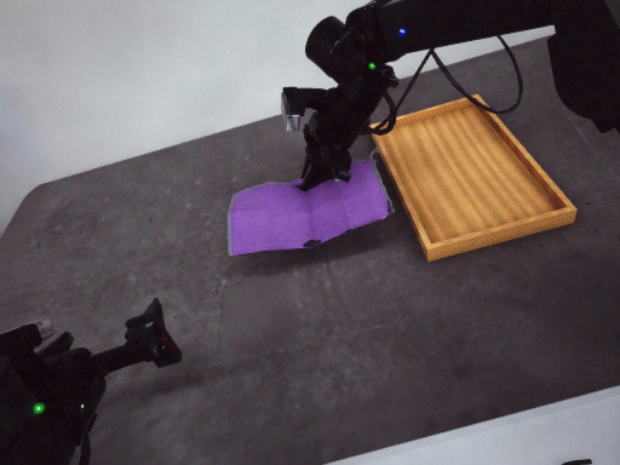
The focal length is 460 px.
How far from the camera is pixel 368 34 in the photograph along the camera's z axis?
476 millimetres

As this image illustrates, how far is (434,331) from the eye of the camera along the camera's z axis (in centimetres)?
55.6

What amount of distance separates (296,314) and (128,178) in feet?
1.760

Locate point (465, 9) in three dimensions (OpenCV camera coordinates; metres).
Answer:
(0.126, -0.181, 0.374)

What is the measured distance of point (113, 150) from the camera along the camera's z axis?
0.992m

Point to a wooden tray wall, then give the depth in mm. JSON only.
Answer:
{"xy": [517, 229], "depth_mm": 610}

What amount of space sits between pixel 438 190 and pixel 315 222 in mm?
218

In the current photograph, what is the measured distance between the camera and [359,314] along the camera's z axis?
59.7 centimetres

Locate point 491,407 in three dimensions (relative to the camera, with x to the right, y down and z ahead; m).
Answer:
(0.189, 0.183, 0.481)

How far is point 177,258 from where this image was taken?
2.466 ft

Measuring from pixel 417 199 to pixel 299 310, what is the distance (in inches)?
9.89

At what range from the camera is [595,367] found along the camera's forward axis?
1.588ft

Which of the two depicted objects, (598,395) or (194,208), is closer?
(598,395)

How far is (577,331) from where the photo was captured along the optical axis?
0.515 m

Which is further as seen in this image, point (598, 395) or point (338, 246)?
point (338, 246)

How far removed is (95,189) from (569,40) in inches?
35.39

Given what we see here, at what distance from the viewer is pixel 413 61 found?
3.119 ft

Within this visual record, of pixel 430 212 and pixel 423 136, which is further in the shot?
pixel 423 136
